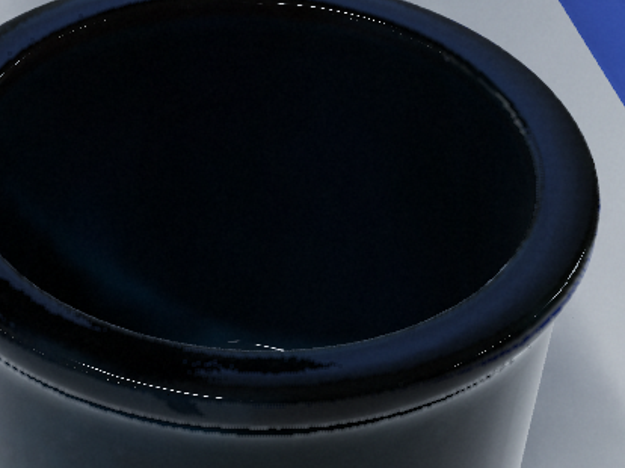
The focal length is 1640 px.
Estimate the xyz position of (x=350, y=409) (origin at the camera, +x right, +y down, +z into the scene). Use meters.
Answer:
(0.005, 0.022, 0.209)

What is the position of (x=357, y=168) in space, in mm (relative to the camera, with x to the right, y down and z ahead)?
(8, -12, 294)

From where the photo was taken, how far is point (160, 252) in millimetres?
307

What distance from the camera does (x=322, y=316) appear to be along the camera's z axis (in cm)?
31.8

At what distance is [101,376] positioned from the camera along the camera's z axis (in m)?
0.208

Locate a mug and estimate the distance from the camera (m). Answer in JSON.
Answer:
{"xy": [272, 459], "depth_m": 0.217}

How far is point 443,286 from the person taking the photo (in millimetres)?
292

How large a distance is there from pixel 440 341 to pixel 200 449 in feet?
0.113

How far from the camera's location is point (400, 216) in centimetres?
29.4

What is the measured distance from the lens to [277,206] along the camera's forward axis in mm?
304

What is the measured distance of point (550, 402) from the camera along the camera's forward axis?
339 millimetres

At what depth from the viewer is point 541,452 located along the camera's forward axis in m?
0.328

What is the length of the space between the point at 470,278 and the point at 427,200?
0.63 inches

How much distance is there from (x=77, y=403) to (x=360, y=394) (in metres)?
0.038
